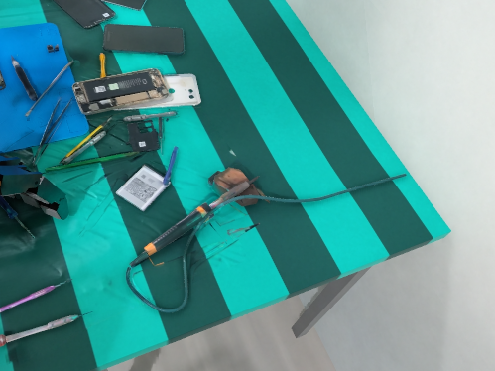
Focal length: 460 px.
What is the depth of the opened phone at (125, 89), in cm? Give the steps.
Physical span ~ 15.5 cm
Edge pixels: (76, 100), (164, 82)
Apparent span = sqrt((164 - 76)**2 + (100 - 82)**2) = 90 px
Distance = focal length * physical span / apparent span = 460 * 15.5 / 90 = 79.2 cm
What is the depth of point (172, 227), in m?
0.672
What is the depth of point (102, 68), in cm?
84.2
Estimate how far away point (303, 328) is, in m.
1.315
